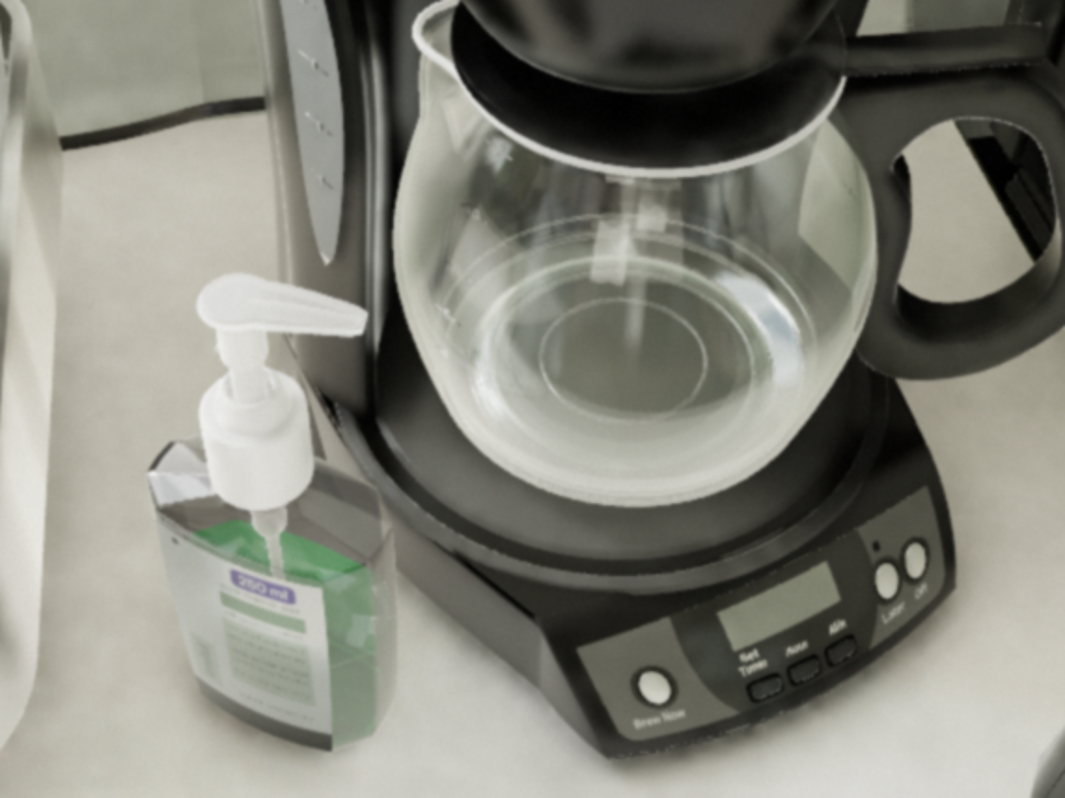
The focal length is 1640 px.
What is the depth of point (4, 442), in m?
0.463
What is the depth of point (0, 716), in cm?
45.1
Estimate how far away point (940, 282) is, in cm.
65.5
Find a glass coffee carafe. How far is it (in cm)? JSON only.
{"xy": [575, 323], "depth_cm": 45.3}
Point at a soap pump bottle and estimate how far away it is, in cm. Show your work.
Pixel: (247, 584)
Edges: (156, 527), (381, 500)
Size in the image = sqrt((381 - 156)**2 + (527 - 500)**2) = 227 px
Physical size ~ 6.4 cm
Depth = focal length * physical size / size in the image = 1640 * 6.4 / 227 = 46.2 cm
